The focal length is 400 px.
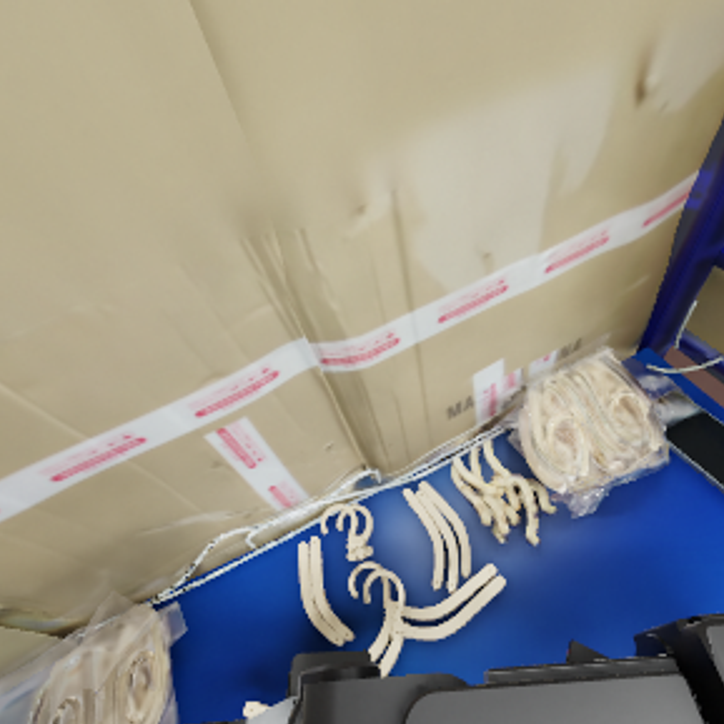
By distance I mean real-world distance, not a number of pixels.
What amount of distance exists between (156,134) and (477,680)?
53.3 centimetres

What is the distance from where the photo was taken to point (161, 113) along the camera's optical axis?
243 millimetres

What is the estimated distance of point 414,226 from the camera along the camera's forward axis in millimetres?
329

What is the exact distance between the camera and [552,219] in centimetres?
37.9

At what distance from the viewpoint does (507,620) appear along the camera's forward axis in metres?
0.410

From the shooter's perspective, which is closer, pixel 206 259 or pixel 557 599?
pixel 206 259

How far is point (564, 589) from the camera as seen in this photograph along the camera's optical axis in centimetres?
41.4

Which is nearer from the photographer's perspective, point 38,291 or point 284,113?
point 284,113

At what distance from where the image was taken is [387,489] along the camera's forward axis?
1.784ft

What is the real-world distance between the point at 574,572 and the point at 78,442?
0.516 metres

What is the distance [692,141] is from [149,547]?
0.748 m

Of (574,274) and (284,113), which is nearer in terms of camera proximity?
(284,113)

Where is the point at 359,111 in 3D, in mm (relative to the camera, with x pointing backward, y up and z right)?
(-264, 153, 3)

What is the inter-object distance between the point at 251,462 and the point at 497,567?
31.2 centimetres

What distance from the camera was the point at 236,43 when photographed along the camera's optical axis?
229mm

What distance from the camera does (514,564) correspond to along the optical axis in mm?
443

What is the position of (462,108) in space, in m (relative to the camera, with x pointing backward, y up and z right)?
(-0.289, 0.173, 0.075)

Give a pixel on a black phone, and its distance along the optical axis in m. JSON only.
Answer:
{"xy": [717, 457], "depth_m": 0.456}

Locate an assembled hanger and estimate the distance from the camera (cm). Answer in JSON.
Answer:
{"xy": [497, 582], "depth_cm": 42.7}
